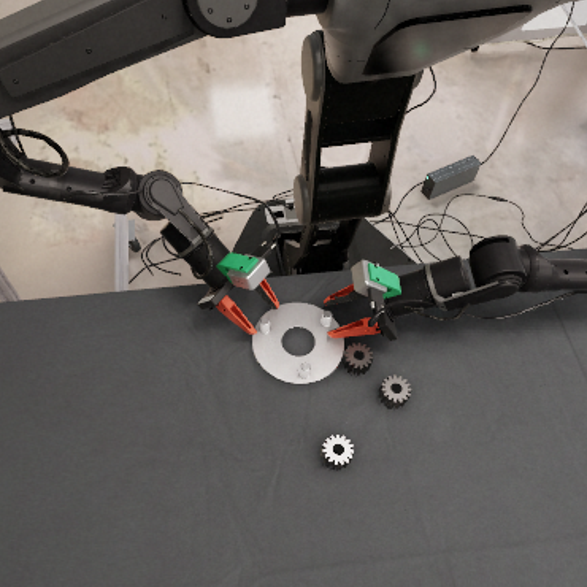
(1) How do the silver carrier plate @ (280, 362) and the charger @ (454, 178) compare, which is closer to the camera?
Solution: The silver carrier plate.
(2) Please tell me the depth of the spot at pixel (226, 24) as seen from the camera.
Solution: Approximately 58.8 cm.
(3) Can you tell how far the spot at pixel (495, 226) is from the camera?
Solution: Approximately 224.0 cm.
(4) Need depth of the spot at pixel (314, 184) from the camera.
Solution: Approximately 115.4 cm.
(5) Give me the range from the camera to the spot at pixel (230, 30).
Solution: Approximately 59.6 cm.
(6) need distance the charger @ (454, 178) to the silver carrier plate @ (280, 362)
Solution: Approximately 163.6 cm.
